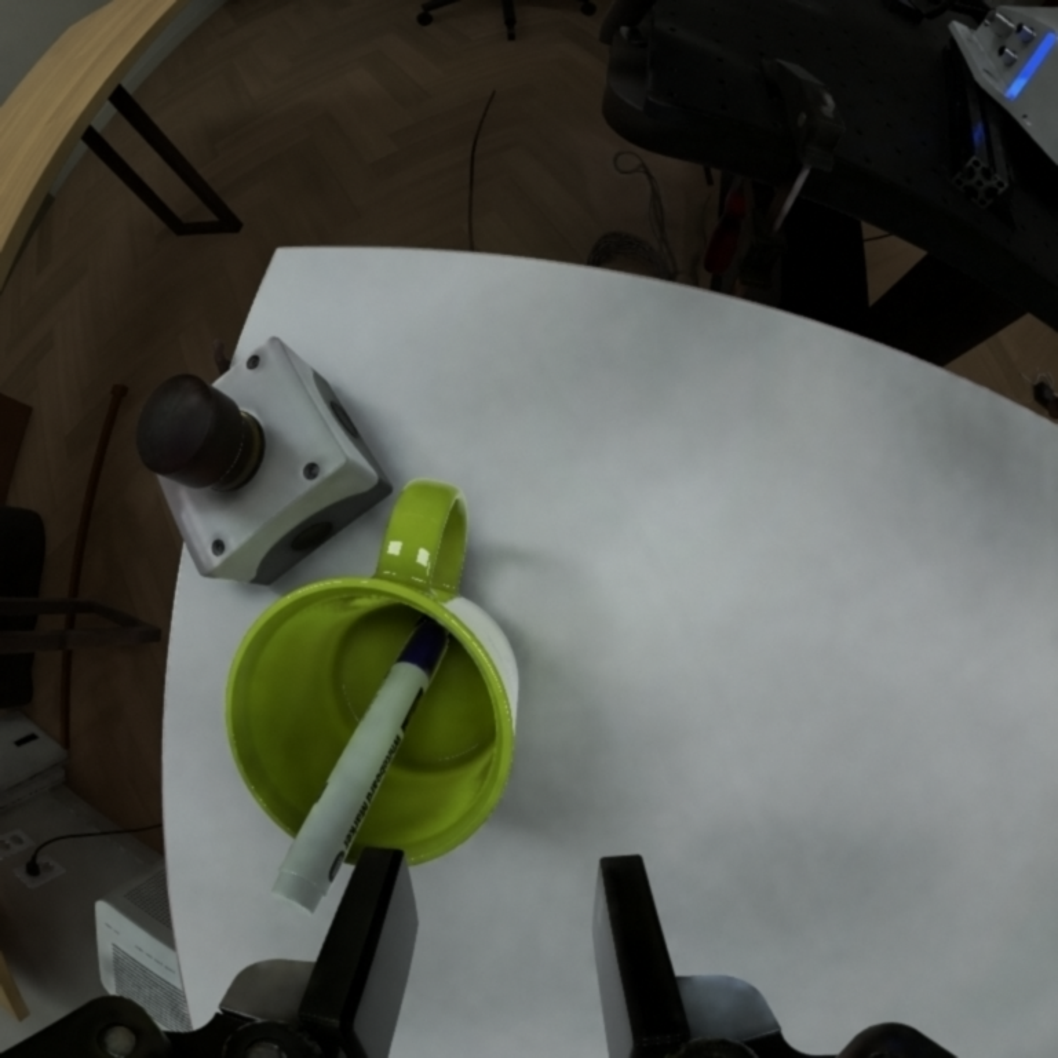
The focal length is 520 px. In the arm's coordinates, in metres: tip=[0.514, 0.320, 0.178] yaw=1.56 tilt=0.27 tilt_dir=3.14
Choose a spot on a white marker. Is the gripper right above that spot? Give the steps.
White marker: pixel (353, 781)
Going straight down, the gripper lands at: (519, 716)
Gap right in the image ≈ -0.046 m
Gap up in the image ≈ -0.001 m
Image right, in the arm's axes = (cos(yaw), sin(yaw)) = (cos(1.56), sin(1.56)) = (0.011, 1.000)
Image up, in the arm's axes = (-sin(yaw), cos(yaw)) = (-1.000, 0.011)
Move = gap right × image right + gap up × image up = -0.046 × (0.011, 1.000) + (-0.001) × (-1.000, 0.011) = (0.000, -0.046) m
Target = tip + move = (0.514, 0.320) + (0.000, -0.046) = (0.514, 0.274) m
Distance to move = √(0.000² + (-0.046)²) = 0.046 m
Lined up (within 0.02 m)? 0.046 ≥ 0.02, so no
